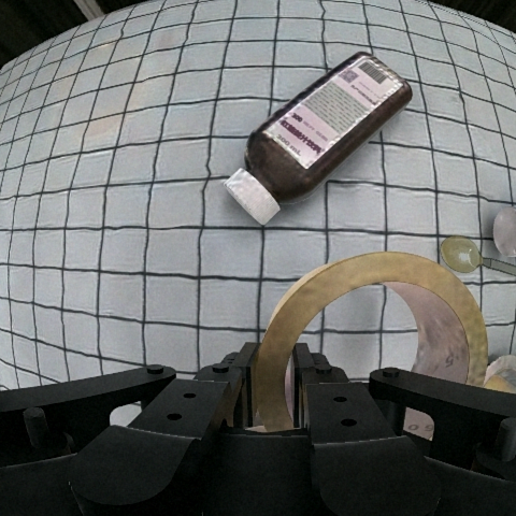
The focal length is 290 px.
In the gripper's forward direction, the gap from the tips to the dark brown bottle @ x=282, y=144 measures 2.3 inches.
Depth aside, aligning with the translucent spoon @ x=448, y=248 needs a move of 5.4 inches to the right and 2.3 inches up.
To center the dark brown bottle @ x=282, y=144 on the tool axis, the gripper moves 0.1 inches to the right and 4.9 inches up.
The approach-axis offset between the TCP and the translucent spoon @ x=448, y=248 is 3.7 inches.
